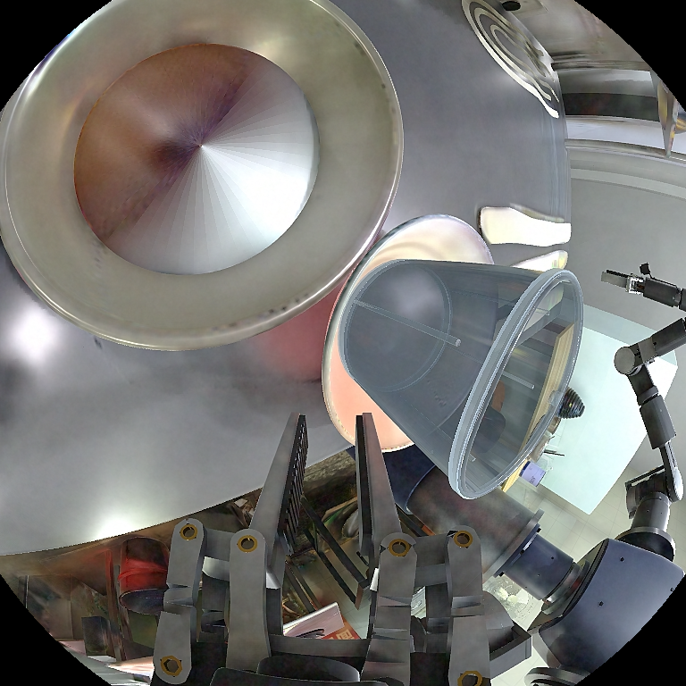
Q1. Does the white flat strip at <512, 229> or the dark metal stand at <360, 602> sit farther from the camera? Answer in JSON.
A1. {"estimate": "dark metal stand"}

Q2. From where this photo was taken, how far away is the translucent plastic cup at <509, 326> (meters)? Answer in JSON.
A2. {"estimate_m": 0.103}

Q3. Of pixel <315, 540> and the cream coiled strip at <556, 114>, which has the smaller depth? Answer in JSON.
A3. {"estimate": "cream coiled strip at <556, 114>"}

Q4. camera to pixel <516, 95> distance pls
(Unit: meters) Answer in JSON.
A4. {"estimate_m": 0.308}

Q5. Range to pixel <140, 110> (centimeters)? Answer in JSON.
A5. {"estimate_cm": 10.1}

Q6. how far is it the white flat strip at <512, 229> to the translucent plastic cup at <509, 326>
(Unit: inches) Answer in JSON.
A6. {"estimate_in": 15.4}

